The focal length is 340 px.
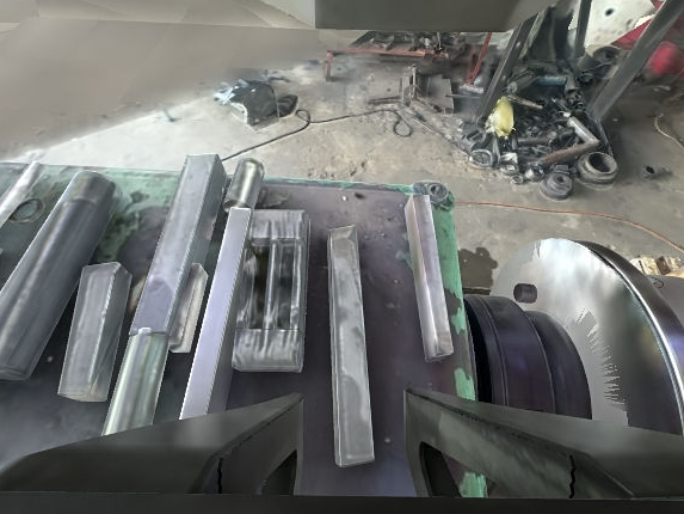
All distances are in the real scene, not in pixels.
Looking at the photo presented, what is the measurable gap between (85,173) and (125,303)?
0.066m

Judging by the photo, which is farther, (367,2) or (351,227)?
(351,227)

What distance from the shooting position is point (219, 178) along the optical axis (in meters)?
0.169

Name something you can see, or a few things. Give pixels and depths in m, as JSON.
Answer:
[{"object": "long grey metal bar", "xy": [151, 312], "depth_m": 0.124}, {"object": "slotted tool holder", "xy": [277, 338], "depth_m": 0.122}]

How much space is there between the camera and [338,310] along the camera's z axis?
0.130m

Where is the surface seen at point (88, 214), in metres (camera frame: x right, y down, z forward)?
(-0.111, -0.019, 0.148)

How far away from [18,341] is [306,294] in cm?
10.3

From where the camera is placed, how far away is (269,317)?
0.413 ft

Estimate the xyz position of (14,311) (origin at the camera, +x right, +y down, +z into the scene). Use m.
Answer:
(-0.118, 0.020, 0.120)

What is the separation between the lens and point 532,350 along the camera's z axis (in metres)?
0.186

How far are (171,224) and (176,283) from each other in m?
0.029

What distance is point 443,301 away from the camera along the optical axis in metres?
0.134

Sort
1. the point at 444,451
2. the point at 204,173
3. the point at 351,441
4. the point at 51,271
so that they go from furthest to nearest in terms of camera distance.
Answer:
the point at 204,173 → the point at 51,271 → the point at 351,441 → the point at 444,451

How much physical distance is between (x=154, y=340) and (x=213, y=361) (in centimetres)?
2.5

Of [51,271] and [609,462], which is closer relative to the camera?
[609,462]

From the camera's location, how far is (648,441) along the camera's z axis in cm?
3.6

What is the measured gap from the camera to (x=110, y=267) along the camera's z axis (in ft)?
0.454

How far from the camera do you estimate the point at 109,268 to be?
0.453 feet
